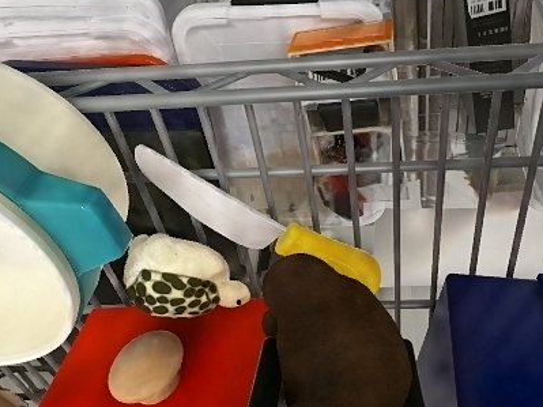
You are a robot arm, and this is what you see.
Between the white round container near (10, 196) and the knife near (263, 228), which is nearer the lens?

The white round container

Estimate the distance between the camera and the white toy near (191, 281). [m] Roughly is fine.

0.22 metres

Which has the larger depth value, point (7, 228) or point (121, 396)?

Point (7, 228)

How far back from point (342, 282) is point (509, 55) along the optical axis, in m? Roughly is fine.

0.04 metres

